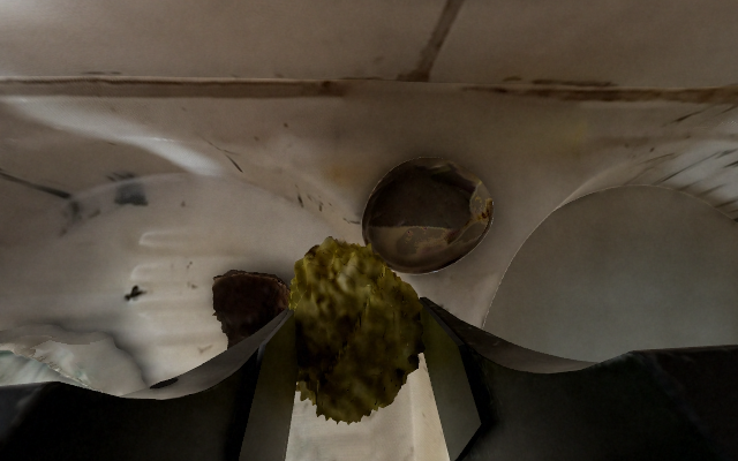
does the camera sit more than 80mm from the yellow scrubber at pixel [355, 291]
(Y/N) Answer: Y
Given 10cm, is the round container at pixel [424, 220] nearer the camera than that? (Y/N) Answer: N
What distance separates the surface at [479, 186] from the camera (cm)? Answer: Depth: 21.0cm.
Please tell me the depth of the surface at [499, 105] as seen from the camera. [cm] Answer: Looks like 20.8cm.
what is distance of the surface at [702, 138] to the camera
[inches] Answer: Maybe 10.0in.
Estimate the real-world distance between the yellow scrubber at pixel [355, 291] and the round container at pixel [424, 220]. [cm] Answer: Best guess: 11.7cm.
